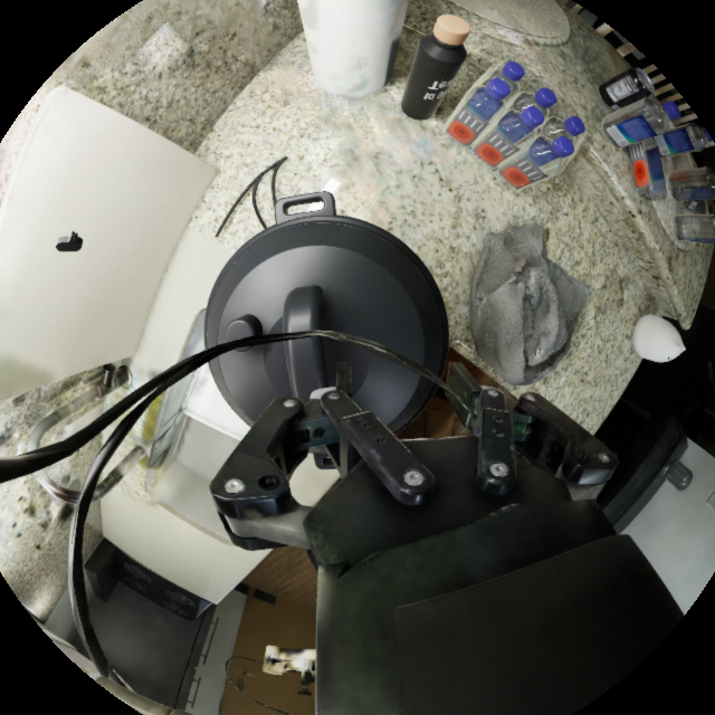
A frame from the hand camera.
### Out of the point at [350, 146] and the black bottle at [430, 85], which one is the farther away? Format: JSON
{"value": "point at [350, 146]"}

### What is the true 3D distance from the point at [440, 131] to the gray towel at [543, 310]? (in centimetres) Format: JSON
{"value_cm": 37.8}

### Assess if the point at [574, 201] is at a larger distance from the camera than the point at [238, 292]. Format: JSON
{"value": true}

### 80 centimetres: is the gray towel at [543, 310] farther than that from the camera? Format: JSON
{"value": false}

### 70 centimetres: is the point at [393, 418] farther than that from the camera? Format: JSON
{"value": false}

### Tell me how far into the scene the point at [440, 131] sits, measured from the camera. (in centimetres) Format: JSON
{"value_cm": 39.9}

